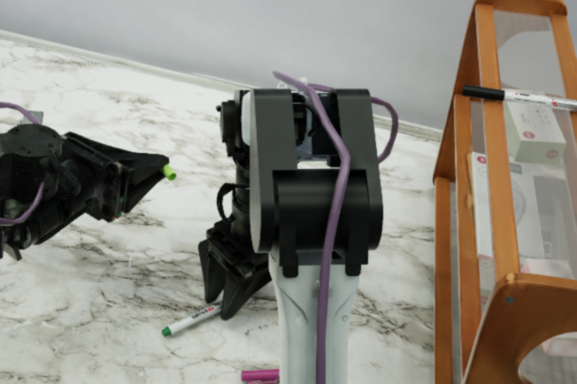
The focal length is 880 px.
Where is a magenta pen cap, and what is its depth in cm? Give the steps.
Position in the image: (247, 377)
Edge pixels: (241, 377), (278, 375)
Size in pixels = √((278 - 241)² + (377 - 375)²) = 37 px
True size ≈ 4.1 cm
Distance = focal length × true size / size in pixels = 880 × 4.1 / 37 = 97.5 cm
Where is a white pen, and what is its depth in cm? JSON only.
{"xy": [197, 318], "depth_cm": 101.6}
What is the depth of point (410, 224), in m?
1.177
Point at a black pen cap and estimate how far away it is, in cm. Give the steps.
Position in the image: (483, 94)
Edge pixels: (462, 90), (504, 95)
Size in pixels = √((504 - 462)² + (95 - 90)²) = 42 px
True size ≈ 4.2 cm
Distance = focal length × true size / size in pixels = 880 × 4.2 / 42 = 88.0 cm
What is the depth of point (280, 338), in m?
0.682
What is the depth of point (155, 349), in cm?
98.9
